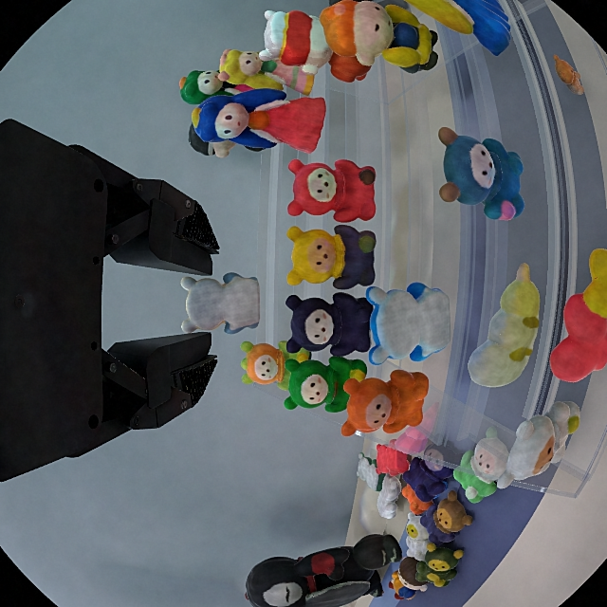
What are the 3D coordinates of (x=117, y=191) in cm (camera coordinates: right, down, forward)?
(-7.8, -4.7, 9.8)

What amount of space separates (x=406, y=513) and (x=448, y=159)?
337 millimetres

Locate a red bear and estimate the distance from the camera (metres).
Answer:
(310, 193), 0.166 metres

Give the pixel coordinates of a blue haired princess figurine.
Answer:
(256, 121)

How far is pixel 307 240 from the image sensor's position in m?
0.171

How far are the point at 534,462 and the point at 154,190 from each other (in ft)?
0.691

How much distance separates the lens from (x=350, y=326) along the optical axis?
182mm

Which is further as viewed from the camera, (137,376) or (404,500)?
(404,500)

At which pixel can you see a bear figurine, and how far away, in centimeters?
[231,296], 18.9 centimeters

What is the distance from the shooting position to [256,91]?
168 mm

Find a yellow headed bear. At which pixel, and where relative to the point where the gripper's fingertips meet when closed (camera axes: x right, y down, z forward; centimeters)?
(341,257), offset (9.0, -2.8, -2.4)

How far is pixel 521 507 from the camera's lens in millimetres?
128

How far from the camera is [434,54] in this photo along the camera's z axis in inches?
4.79

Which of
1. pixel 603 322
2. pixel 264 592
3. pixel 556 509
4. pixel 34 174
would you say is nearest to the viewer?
pixel 34 174

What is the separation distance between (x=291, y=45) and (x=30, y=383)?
0.210 m

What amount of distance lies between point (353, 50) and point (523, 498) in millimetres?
309

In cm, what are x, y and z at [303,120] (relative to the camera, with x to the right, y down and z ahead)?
(0.0, -13.3, 18.4)

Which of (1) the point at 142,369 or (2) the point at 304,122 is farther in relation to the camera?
(2) the point at 304,122

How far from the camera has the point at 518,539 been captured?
120mm

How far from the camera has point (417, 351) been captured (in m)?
0.141

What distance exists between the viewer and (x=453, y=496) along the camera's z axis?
18.8cm
